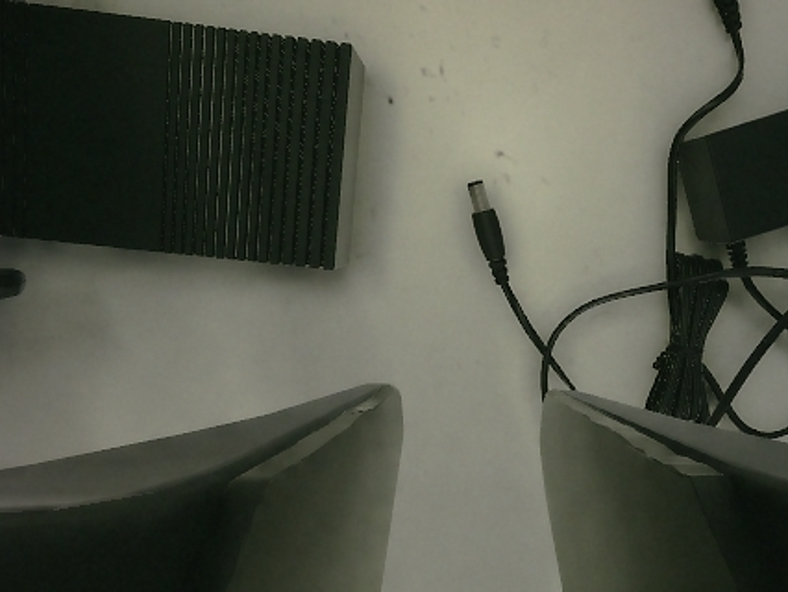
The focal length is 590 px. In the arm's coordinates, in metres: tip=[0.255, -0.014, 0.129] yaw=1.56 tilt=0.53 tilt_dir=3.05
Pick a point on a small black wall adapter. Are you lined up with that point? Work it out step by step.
Small black wall adapter: at (740, 206)
Spot straight below the gripper: (454, 286)
Gap right in the image ≈ 0.088 m
Gap up in the image ≈ 0.027 m
Image right, in the arm's axes = (cos(yaw), sin(yaw)) = (cos(1.56), sin(1.56)) = (0.011, 1.000)
Image up, in the arm's axes = (-sin(yaw), cos(yaw)) = (-1.000, 0.011)
Move = gap right × image right + gap up × image up = 0.088 × (0.011, 1.000) + 0.027 × (-1.000, 0.011) = (-0.026, 0.088) m
Target = tip + move = (0.255, -0.014) + (-0.026, 0.088) = (0.229, 0.074) m
Length of the move = √((-0.026)² + 0.088²) = 0.092 m
Lined up (within 0.02 m)? 0.092 ≥ 0.02, so no
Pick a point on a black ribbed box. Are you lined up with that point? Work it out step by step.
Black ribbed box: at (198, 95)
Spot straight below the gripper: (454, 286)
Gap right in the image ≈ -0.073 m
Gap up in the image ≈ 0.059 m
Image right, in the arm's axes = (cos(yaw), sin(yaw)) = (cos(1.56), sin(1.56)) = (0.011, 1.000)
Image up, in the arm's axes = (-sin(yaw), cos(yaw)) = (-1.000, 0.011)
Move = gap right × image right + gap up × image up = -0.073 × (0.011, 1.000) + 0.059 × (-1.000, 0.011) = (-0.060, -0.072) m
Target = tip + move = (0.255, -0.014) + (-0.060, -0.072) = (0.195, -0.086) m
Length of the move = √((-0.060)² + (-0.072)²) = 0.094 m
Lined up (within 0.02 m)? 0.094 ≥ 0.02, so no
